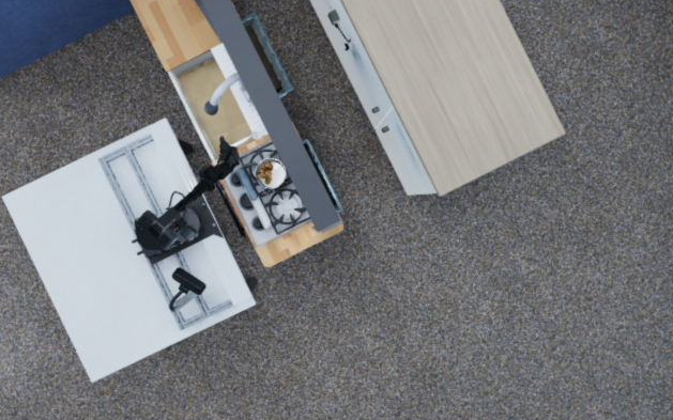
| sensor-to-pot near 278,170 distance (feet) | 6 |
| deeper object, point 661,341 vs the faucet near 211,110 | point 661,341 |
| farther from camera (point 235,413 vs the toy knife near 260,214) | point 235,413 |
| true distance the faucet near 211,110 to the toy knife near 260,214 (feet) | 1 |
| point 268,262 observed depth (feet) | 6 |
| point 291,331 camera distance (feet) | 8 |
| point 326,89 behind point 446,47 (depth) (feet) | 2 |
